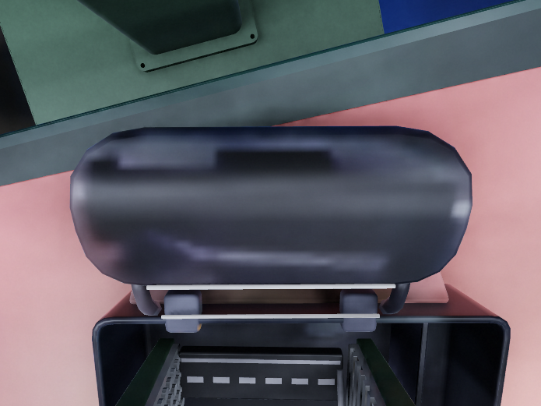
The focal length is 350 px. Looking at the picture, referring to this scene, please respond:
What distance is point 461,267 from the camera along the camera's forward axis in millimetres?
141

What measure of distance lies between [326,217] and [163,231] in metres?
0.04

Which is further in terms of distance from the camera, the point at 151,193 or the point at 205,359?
the point at 205,359

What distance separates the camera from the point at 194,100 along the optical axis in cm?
12.9

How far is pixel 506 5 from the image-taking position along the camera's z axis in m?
0.12

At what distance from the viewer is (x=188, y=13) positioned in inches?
15.46

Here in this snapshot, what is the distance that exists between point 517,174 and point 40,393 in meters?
0.21

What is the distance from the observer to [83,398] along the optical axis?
0.490 feet

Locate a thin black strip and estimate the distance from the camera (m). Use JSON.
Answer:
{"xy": [226, 365], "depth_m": 0.107}

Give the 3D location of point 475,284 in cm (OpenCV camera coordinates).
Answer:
(8.2, 3.3, 14.2)

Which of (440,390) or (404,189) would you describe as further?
(440,390)

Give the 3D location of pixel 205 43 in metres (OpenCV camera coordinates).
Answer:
(-0.094, -0.229, 0.507)

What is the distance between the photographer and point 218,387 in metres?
0.11

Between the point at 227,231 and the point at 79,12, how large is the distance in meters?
0.58

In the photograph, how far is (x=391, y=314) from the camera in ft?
0.34

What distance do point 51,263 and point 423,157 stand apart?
5.44 inches

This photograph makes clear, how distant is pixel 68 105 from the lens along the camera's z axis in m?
0.53

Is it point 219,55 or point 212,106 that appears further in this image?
point 219,55
